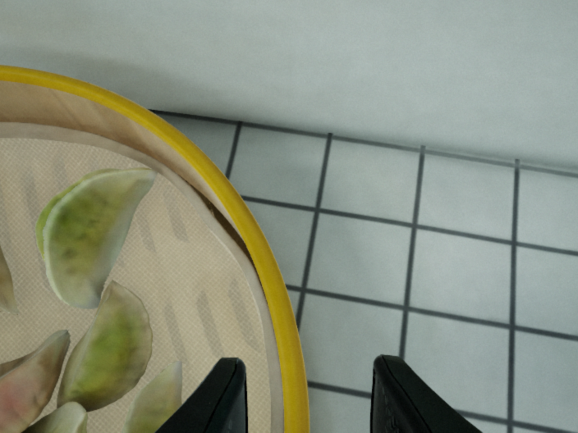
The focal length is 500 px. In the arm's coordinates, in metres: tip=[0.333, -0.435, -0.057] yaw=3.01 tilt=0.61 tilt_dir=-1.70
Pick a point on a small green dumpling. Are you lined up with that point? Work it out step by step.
Small green dumpling: pixel (99, 362)
Spot straight below the gripper: (303, 393)
Error right in the image ≈ -0.072 m
Error up in the image ≈ 0.011 m
Image right, in the arm's axes = (cos(yaw), sin(yaw)) = (cos(3.01), sin(3.01)) = (-0.991, 0.131)
Image up, in the arm's axes = (-sin(yaw), cos(yaw)) = (-0.131, -0.991)
Move = error right · image right + error up · image up = -0.072 · (-0.991, 0.131) + 0.011 · (-0.131, -0.991) = (0.070, -0.020) m
Target = tip + move = (0.333, -0.435) + (0.070, -0.020) = (0.403, -0.455) m
Length of the move = √(0.070² + (-0.020)²) = 0.073 m
Lined up (within 0.02 m)? 0.073 ≥ 0.02, so no
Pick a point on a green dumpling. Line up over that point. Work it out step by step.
Green dumpling: pixel (81, 243)
Spot straight below the gripper: (303, 393)
Error right in the image ≈ -0.083 m
Error up in the image ≈ 0.054 m
Image right, in the arm's axes = (cos(yaw), sin(yaw)) = (cos(3.01), sin(3.01)) = (-0.991, 0.131)
Image up, in the arm's axes = (-sin(yaw), cos(yaw)) = (-0.131, -0.991)
Move = error right · image right + error up · image up = -0.083 · (-0.991, 0.131) + 0.054 · (-0.131, -0.991) = (0.075, -0.064) m
Target = tip + move = (0.333, -0.435) + (0.075, -0.064) = (0.408, -0.499) m
Length of the move = √(0.075² + (-0.064)²) = 0.099 m
Lined up to begin with (within 0.02 m)? 0.099 ≥ 0.02, so no
